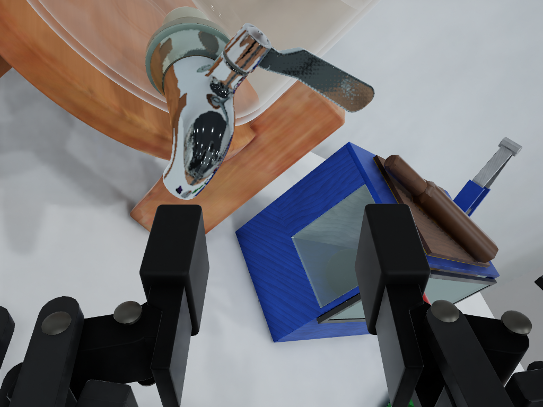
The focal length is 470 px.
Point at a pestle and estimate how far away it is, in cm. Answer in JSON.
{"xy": [444, 219], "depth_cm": 32.7}
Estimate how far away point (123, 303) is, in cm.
7.2
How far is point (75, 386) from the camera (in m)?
0.076
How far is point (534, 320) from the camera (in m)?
1.316
